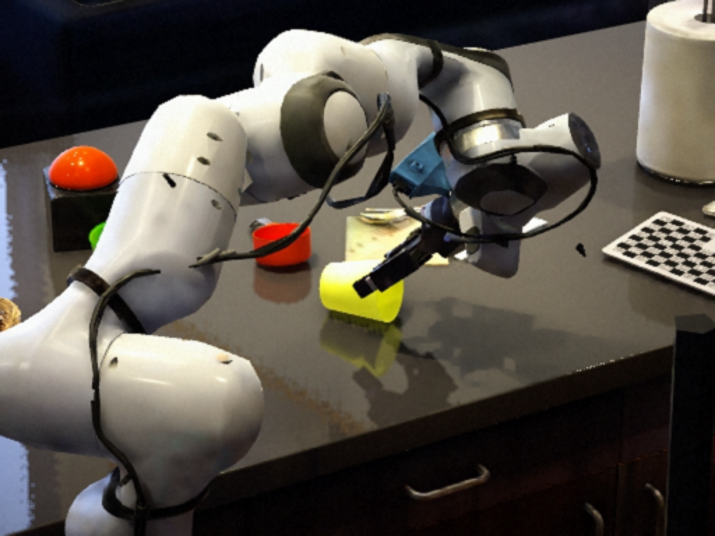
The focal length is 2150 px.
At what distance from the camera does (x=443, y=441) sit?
244.4 centimetres

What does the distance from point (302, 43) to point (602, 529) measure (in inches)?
31.98

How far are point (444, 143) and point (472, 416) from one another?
1.030ft

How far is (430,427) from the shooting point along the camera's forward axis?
2.398 metres

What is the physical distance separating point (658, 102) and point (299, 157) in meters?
1.086

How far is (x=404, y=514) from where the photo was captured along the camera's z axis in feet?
8.055

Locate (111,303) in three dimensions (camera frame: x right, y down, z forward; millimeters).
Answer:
(-212, 31, 1847)

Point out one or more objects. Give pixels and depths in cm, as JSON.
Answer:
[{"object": "black-and-white checkered board", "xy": [672, 258], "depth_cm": 272.8}]

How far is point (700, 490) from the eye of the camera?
1214 mm

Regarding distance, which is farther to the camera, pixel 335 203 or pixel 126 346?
pixel 335 203

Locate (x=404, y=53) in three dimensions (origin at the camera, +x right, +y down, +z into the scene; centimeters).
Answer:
(4.8, -22.2, 222.5)

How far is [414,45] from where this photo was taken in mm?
2269

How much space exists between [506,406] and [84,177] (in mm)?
654

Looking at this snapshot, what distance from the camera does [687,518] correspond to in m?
1.220

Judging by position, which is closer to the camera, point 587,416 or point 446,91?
point 446,91

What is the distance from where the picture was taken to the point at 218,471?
1.822 metres

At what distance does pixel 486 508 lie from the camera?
2520 mm
